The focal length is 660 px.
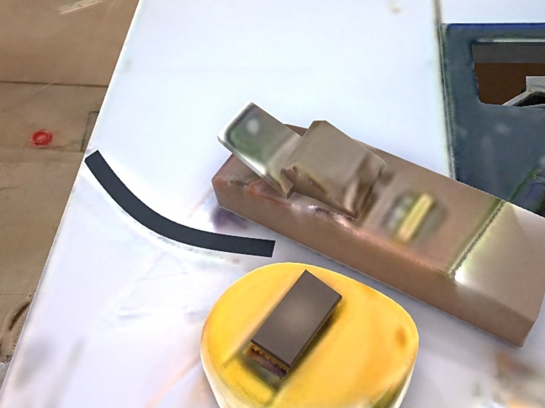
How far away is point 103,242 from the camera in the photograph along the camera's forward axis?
27.4 centimetres

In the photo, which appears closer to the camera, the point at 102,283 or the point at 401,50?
the point at 102,283

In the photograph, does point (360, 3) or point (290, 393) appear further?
point (360, 3)

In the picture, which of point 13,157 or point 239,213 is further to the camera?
point 13,157

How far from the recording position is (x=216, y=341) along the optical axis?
0.209 meters

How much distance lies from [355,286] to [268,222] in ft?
0.193

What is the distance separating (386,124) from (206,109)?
0.086m

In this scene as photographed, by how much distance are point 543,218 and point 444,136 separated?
0.071 meters

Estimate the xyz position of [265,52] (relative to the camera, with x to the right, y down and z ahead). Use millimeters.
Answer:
(-4, -77, 334)

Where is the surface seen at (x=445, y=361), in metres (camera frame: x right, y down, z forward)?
(0.061, 0.055, 0.230)

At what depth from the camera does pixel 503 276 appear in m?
0.218

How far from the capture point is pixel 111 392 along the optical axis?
236 millimetres

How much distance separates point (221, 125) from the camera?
0.306 metres

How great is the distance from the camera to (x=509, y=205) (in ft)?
0.768

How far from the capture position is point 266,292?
0.217 meters

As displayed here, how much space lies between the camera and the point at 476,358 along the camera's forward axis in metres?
0.229

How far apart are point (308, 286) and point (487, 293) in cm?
5.9

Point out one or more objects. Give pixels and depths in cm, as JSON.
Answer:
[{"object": "yellow tape measure", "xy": [266, 357], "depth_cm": 20.5}, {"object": "small brown block plane", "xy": [444, 241], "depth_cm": 22.6}]
